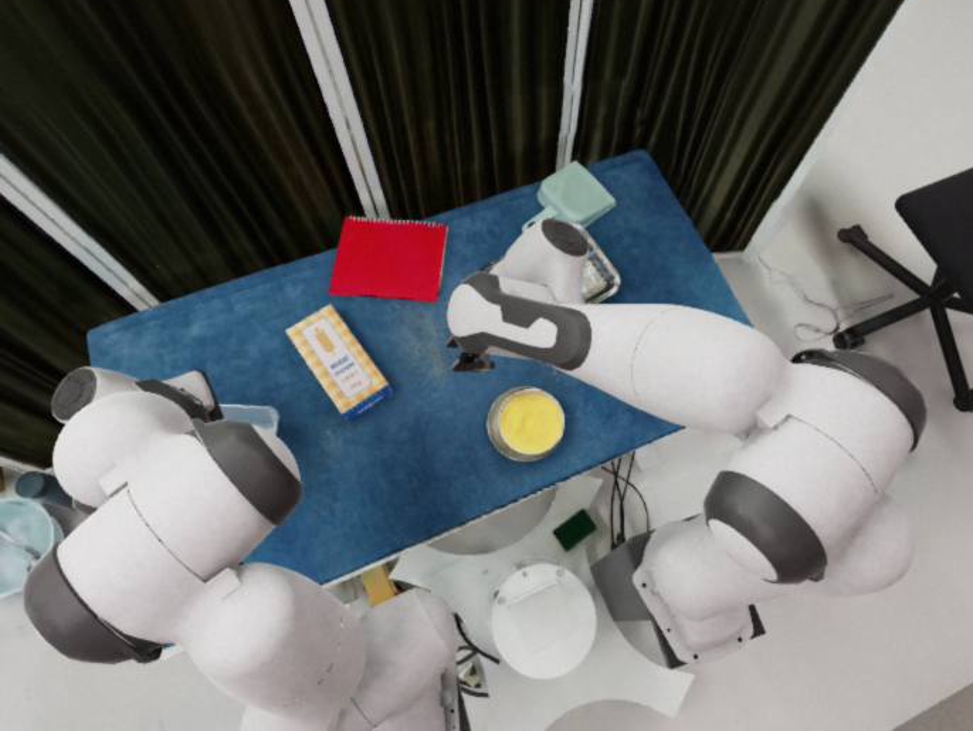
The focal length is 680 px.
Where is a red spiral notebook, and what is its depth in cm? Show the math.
Location: (377, 268)
Edge pixels: (336, 254), (443, 262)
Size in the image = sqrt((443 - 336)^2 + (262 - 254)^2) = 107 px
Real size ≈ 21.8 cm
Distance = focal length * real size / size in the image = 680 * 21.8 / 107 = 138.5 cm
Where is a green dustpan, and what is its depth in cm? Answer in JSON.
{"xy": [580, 195], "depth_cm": 146.4}
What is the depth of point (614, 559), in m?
1.41
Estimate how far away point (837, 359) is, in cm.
57.9
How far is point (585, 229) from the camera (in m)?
1.44
